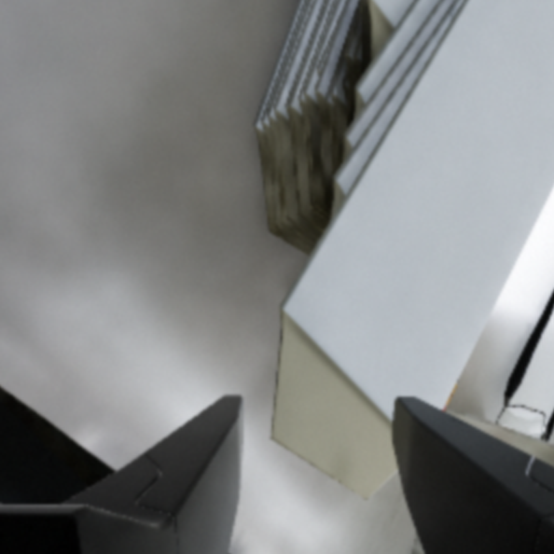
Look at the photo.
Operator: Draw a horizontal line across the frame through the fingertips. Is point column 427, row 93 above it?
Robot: Yes.
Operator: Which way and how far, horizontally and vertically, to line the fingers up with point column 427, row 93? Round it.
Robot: Right 3 cm; up 7 cm.
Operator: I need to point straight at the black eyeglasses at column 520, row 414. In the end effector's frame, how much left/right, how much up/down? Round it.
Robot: Right 16 cm; down 12 cm.
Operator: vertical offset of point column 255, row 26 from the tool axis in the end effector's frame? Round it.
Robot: Up 9 cm.
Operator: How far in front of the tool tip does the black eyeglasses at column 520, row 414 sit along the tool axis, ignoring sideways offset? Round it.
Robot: 22 cm.
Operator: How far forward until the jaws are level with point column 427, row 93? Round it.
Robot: 4 cm.
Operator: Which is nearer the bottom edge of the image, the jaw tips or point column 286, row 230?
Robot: The jaw tips.
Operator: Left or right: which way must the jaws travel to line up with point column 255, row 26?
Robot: Left.
